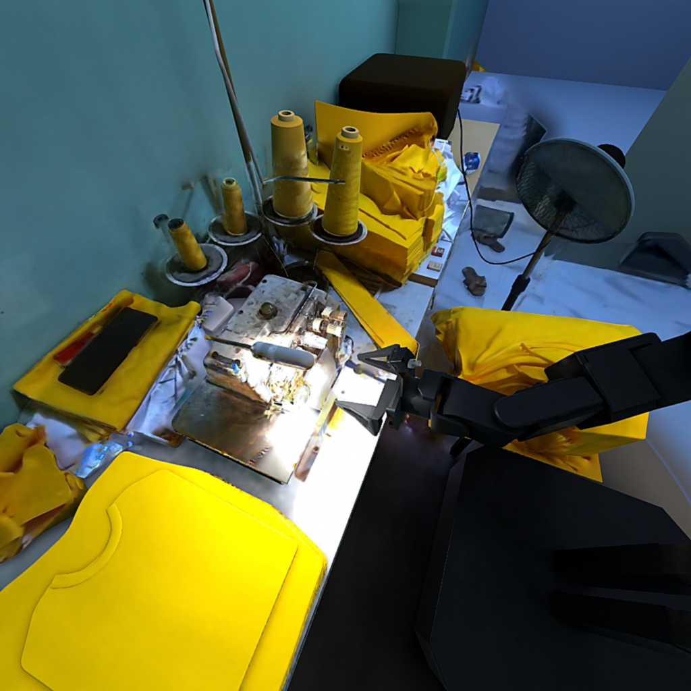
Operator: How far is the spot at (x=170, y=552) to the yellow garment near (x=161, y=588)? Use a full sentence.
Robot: The actual distance between the spot at (x=170, y=552) and the yellow garment near (x=161, y=588) is close to 0.039 m.
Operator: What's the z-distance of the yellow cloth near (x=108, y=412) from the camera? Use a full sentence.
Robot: In camera coordinates, the yellow cloth near (x=108, y=412) has a depth of 0.487 m.
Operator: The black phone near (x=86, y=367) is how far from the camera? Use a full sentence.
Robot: The distance between the camera and the black phone near (x=86, y=367) comes out to 0.513 m.
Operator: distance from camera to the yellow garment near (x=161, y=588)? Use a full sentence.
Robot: Looking through the camera, the yellow garment near (x=161, y=588) is about 0.397 m away.
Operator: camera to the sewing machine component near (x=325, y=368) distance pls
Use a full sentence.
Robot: Seen from the camera, the sewing machine component near (x=325, y=368) lies at a depth of 0.559 m.
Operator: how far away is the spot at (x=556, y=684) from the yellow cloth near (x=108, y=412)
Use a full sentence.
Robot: The estimated distance from the spot at (x=556, y=684) to the yellow cloth near (x=108, y=412) is 1.088 m.
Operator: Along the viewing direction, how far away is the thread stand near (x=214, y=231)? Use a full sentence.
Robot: The distance between the camera and the thread stand near (x=214, y=231) comes out to 0.685 m.
